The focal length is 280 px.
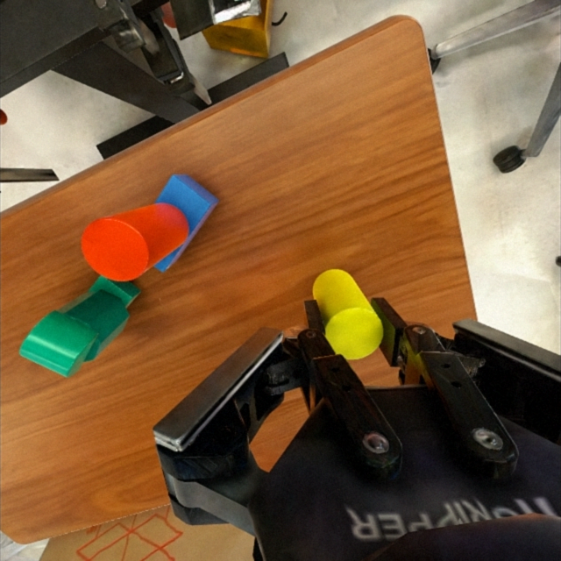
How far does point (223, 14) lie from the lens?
18.6cm

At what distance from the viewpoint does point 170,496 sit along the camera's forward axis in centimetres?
7.7

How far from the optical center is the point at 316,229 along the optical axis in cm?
21.2

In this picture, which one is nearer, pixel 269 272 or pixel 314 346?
pixel 314 346

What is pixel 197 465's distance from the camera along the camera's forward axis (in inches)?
2.72

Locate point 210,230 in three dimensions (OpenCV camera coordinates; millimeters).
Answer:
(-53, -38, 213)

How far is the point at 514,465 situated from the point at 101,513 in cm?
45.2

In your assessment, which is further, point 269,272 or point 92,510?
point 92,510

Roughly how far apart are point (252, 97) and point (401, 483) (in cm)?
20.7

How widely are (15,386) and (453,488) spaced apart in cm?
36.1

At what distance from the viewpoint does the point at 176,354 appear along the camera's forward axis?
0.254 m

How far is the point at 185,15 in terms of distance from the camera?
0.193 m

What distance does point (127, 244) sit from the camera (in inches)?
4.92

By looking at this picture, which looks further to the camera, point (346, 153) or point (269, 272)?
point (269, 272)

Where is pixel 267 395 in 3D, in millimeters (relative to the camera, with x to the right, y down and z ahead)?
(-5, 48, 118)

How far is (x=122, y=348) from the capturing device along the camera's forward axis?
0.251 meters

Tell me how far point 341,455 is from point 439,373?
1.60 inches
